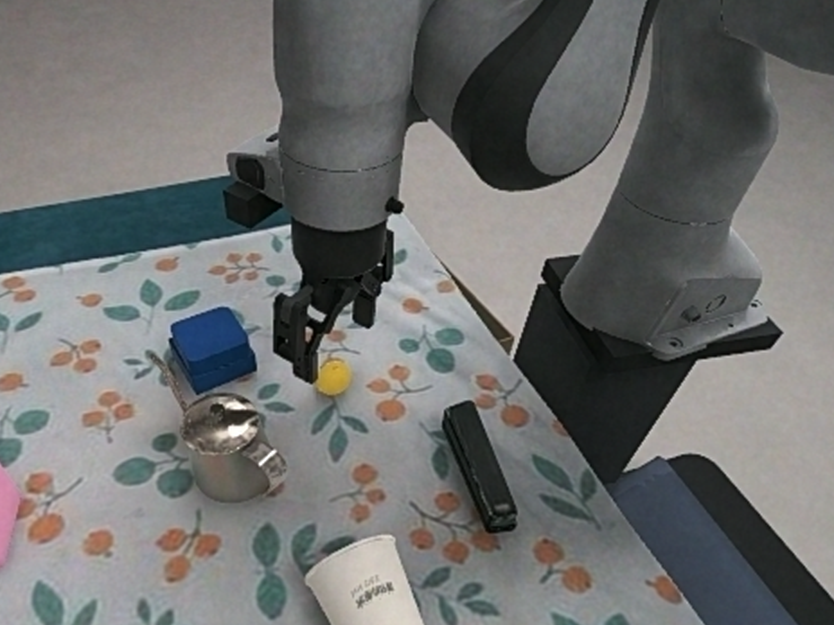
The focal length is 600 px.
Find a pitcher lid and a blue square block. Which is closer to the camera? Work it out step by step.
Pitcher lid: at (221, 415), depth ≈ 48.8 cm
Blue square block: at (225, 345), depth ≈ 59.7 cm
Compare the depths: 48.8 < 59.7
Closer to the camera: pitcher lid
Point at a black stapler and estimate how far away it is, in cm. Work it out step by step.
Pixel: (466, 426)
Opposite edges: (453, 404), (504, 531)
Size in the image = √((504 − 453)² + (531 − 404)²) = 137 px
Physical size ≈ 12.0 cm
Distance = focal length × physical size / size in the image = 600 × 12.0 / 137 = 52.6 cm
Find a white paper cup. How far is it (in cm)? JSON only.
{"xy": [354, 577], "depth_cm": 42.1}
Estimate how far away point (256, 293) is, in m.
0.718
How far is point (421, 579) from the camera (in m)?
0.490
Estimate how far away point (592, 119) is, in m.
0.323
